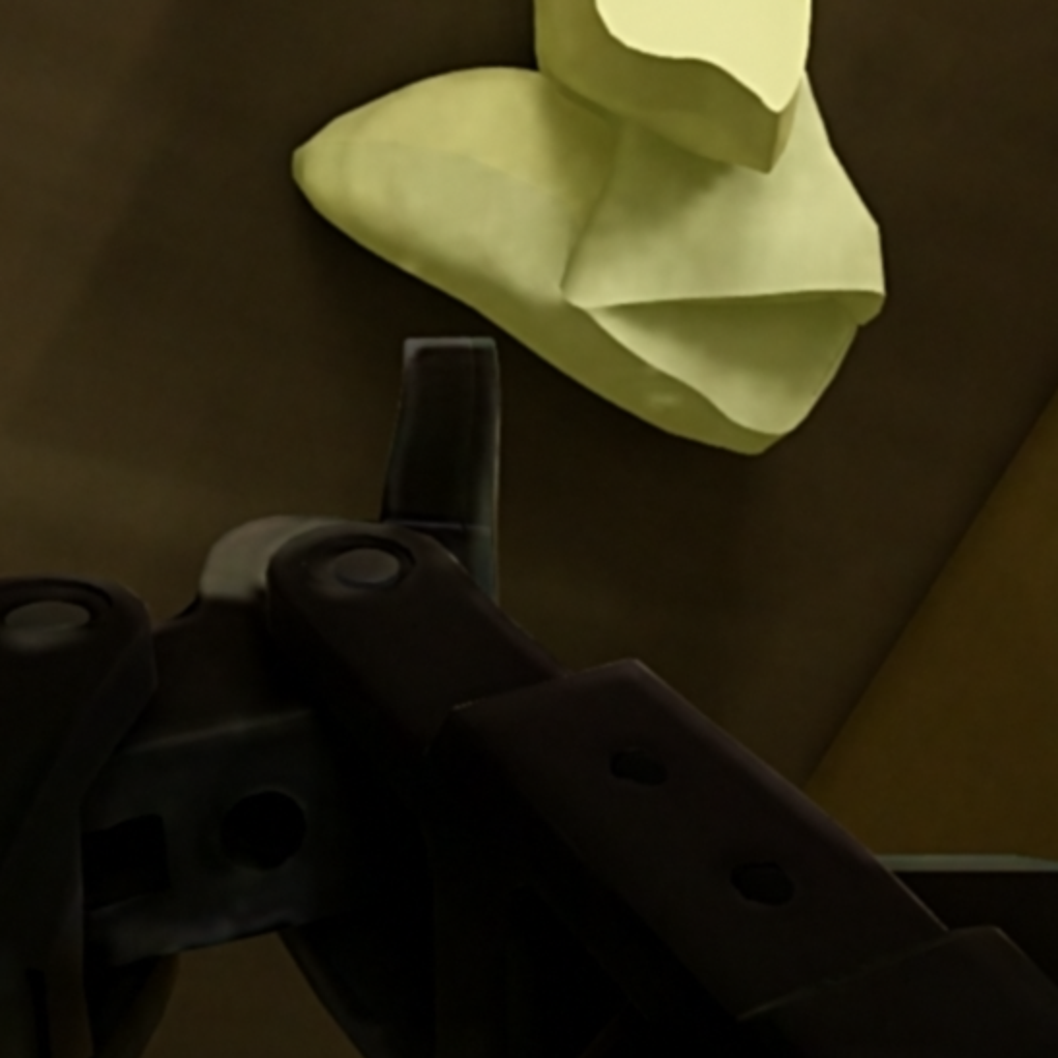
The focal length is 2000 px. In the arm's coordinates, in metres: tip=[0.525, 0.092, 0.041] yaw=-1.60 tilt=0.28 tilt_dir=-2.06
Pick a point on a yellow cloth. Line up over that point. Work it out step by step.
Yellow cloth: at (650, 86)
Going straight down, the gripper lands at: (608, 103)
Error right in the picture ≈ 0.002 m
Error up in the picture ≈ 0.006 m
Picture right, in the arm's axes = (cos(yaw), sin(yaw)) = (cos(-1.60), sin(-1.60)) = (-0.029, -1.000)
Picture up, in the arm's axes = (-sin(yaw), cos(yaw)) = (1.000, -0.029)
Move = error right · picture right + error up · picture up = 0.002 · (-0.029, -1.000) + 0.006 · (1.000, -0.029) = (0.006, -0.002) m
Target = tip + move = (0.525, 0.092) + (0.006, -0.002) = (0.531, 0.090) m
Distance to move = √(0.006² + (-0.002)²) = 0.006 m
Lined up before moving (within 0.02 m)? 0.006 < 0.02, so yes
